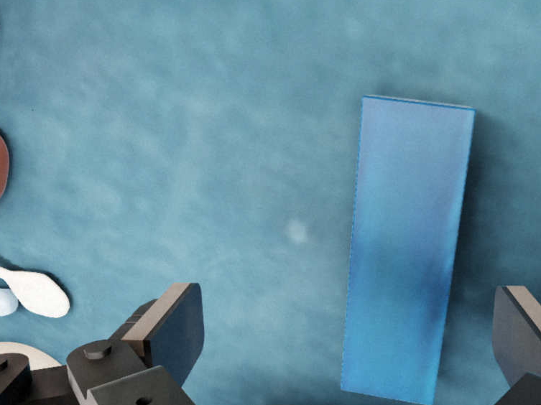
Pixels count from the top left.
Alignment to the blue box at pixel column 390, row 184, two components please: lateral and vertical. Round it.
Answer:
right: 2cm, then up: 2cm
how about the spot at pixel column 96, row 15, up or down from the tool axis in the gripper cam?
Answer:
up
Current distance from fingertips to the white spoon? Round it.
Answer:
29cm
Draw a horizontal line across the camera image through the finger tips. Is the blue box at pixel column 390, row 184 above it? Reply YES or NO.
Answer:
YES
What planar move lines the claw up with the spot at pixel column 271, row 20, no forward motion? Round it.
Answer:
left: 4cm, then up: 10cm
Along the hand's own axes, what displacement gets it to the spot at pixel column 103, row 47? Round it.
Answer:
left: 15cm, then up: 9cm, then forward: 17cm
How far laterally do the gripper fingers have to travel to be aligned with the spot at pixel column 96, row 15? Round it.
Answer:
left: 15cm
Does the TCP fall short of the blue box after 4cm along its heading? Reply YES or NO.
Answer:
YES
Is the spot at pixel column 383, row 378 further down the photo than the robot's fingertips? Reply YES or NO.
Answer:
YES
